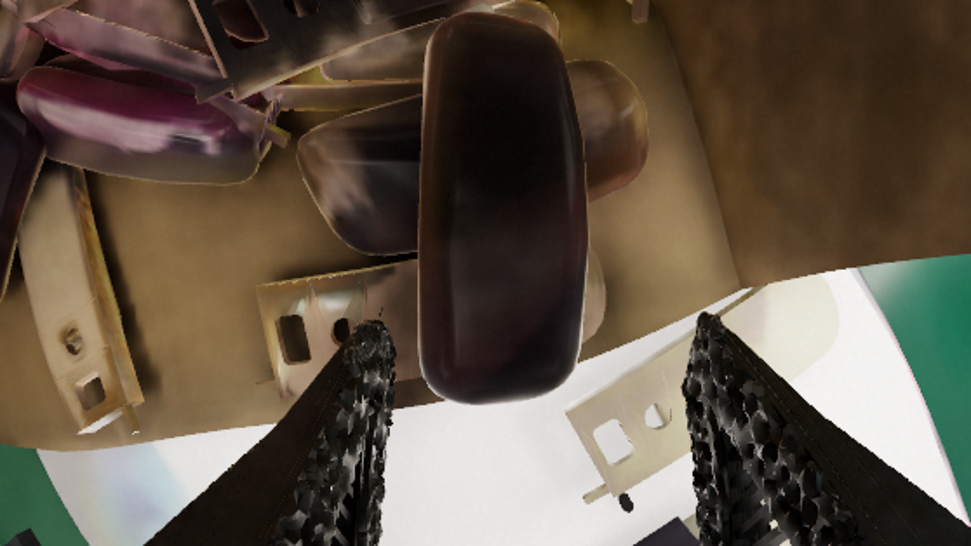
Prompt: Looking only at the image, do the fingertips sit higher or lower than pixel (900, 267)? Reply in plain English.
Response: In the image, the fingertips appear lower than pixel (900, 267).

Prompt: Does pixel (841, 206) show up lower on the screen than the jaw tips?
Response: No.

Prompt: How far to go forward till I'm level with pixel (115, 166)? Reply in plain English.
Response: Something like 6.0 cm.

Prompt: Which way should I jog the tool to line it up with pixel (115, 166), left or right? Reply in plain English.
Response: Left, that's it.

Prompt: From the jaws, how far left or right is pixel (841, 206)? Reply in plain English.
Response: Should be 7.5 cm to the right.

